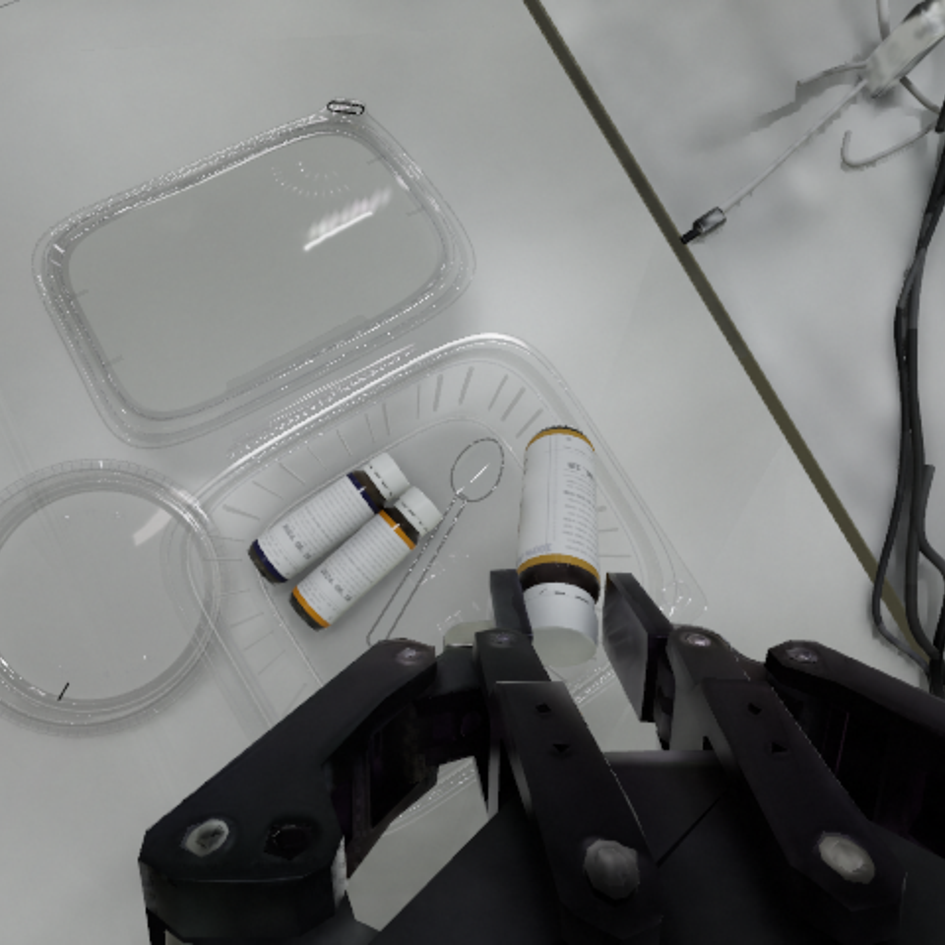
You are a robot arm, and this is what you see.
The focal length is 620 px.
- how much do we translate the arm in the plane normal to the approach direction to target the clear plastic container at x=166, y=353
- Left: 15.5 cm, then up: 6.3 cm
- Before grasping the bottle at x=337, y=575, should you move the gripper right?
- No
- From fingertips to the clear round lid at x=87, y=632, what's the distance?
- 23.2 cm
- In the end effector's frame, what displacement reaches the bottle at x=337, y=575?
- Left: 7.9 cm, then down: 3.4 cm, then forward: 10.7 cm
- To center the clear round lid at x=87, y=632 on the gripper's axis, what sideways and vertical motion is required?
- Left: 19.5 cm, then down: 6.2 cm
